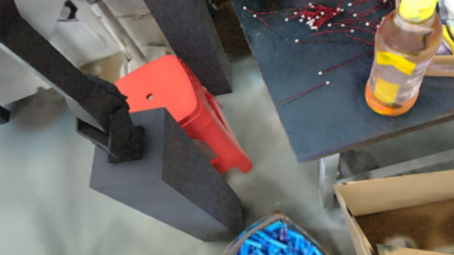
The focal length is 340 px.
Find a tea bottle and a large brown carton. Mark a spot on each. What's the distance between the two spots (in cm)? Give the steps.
Tea bottle: pixel (414, 47), depth ≈ 35.2 cm
Large brown carton: pixel (431, 186), depth ≈ 72.7 cm
Difference in the image plane ≈ 37.4 cm
Depth difference = 72.7 − 35.2 = 37.5 cm
Distance = √(difference in the image plane² + depth difference²) = √(37.4² + 37.5²) = 53.0 cm
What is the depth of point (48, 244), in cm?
140.0
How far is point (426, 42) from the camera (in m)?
0.348
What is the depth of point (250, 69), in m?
1.495
